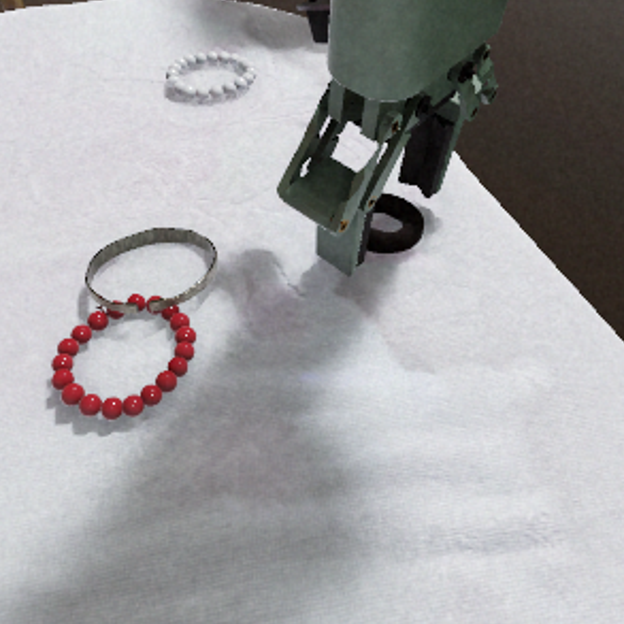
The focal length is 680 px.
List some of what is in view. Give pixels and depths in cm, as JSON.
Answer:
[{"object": "thick dark ring", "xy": [392, 203], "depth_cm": 36.4}, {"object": "red bead bracelet", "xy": [62, 358], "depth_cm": 29.8}, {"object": "metal cuff bangle", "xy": [96, 265], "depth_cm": 34.2}, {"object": "light grey bead bracelet", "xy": [241, 62], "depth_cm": 49.2}]

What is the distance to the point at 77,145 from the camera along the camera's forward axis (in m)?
0.440

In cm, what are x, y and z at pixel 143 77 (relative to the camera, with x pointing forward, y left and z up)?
(49.6, 12.6, 17.8)

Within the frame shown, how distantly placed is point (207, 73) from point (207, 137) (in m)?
0.092

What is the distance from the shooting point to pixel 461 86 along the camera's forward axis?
291 millimetres

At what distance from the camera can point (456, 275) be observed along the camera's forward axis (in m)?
0.340

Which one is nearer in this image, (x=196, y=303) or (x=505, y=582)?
(x=505, y=582)

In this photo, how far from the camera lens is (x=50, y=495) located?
274 millimetres

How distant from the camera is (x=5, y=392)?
30.2 cm

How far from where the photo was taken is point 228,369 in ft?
0.985

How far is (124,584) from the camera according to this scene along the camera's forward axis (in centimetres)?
24.9

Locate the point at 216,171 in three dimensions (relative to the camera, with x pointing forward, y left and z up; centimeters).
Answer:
(40.8, 5.8, 8.8)

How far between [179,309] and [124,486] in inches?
3.21

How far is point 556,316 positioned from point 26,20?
0.512 m

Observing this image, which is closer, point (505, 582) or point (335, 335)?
point (505, 582)

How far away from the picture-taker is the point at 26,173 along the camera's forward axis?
0.425 m

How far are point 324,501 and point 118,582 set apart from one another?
74 mm
